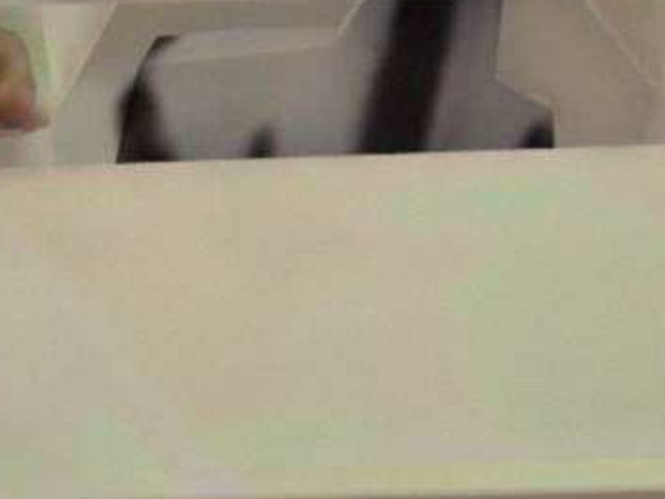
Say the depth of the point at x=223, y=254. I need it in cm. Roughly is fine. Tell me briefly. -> The point at x=223, y=254 sits about 7 cm away.
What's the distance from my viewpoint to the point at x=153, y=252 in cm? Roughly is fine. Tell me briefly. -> It's 7 cm away.
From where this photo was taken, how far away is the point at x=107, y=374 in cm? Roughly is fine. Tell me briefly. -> The camera is 6 cm from the point at x=107, y=374.
